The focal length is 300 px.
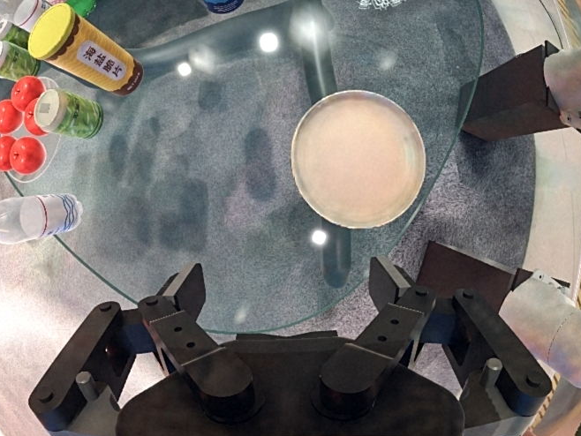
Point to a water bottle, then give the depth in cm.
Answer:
[18, 226], 26.8 cm

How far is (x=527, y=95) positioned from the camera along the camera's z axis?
0.454 meters

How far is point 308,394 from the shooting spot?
0.059 metres

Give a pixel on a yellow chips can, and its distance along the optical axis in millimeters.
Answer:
[64, 50], 223 millimeters

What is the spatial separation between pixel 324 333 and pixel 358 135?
1.210 feet

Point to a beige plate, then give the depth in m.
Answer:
(381, 172), 0.414 m

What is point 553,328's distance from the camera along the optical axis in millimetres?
316

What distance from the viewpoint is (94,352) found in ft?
0.227

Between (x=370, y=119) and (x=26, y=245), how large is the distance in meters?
1.235

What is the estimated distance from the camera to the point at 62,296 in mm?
842

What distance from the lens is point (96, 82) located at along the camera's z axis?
324mm

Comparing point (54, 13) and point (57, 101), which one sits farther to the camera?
point (57, 101)

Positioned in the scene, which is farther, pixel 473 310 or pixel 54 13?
pixel 54 13

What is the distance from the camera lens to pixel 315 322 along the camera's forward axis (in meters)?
0.850

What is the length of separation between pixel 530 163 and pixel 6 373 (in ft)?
8.562

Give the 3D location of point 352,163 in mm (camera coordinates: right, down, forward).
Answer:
(89, -78, 412)

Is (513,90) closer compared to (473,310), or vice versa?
(473,310)

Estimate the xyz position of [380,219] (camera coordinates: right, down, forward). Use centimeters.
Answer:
(12.9, 0.2, 41.3)

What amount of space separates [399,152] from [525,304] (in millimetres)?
363

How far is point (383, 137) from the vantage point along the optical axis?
408 millimetres

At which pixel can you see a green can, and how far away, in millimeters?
(74, 123), 335 millimeters
